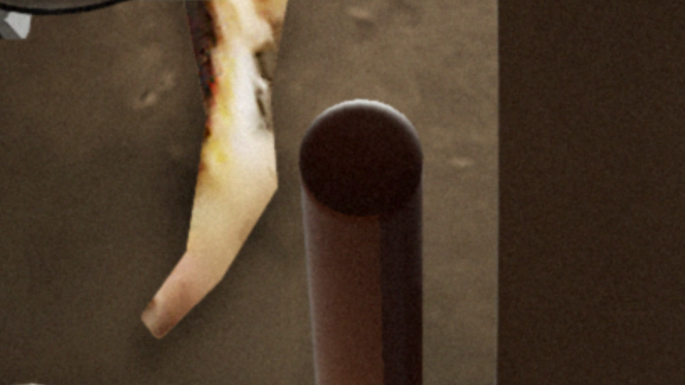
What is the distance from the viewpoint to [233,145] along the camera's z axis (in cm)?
119.3

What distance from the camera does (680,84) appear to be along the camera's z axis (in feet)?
1.869

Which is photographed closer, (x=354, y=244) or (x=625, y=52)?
(x=354, y=244)

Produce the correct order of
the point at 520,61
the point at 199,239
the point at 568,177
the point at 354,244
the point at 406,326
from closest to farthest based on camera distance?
the point at 354,244, the point at 406,326, the point at 520,61, the point at 568,177, the point at 199,239

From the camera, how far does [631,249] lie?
2.092 feet

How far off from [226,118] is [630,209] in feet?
1.899

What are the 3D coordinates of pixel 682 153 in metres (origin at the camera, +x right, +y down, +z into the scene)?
(0.047, -0.005, 0.593)

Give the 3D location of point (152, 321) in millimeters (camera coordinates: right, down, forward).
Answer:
(-52, 36, 1179)

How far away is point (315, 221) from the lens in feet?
1.650

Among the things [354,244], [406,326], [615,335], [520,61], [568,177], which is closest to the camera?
[354,244]

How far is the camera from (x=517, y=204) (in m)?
0.636

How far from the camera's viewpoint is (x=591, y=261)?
0.649 m

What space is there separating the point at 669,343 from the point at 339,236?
0.575 feet

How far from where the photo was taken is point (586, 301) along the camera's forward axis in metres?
0.665

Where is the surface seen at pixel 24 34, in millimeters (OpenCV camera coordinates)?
(-86, -43, 1162)

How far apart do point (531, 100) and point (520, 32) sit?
0.080 ft

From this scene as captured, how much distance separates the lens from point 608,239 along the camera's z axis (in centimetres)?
63.8

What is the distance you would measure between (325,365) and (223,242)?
0.630 meters

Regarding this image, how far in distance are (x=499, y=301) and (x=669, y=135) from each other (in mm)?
91

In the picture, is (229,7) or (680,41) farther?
(229,7)

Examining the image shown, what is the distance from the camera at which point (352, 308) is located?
1.725 ft

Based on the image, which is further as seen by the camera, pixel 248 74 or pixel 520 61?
pixel 248 74

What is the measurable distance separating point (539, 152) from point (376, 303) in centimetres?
9.5
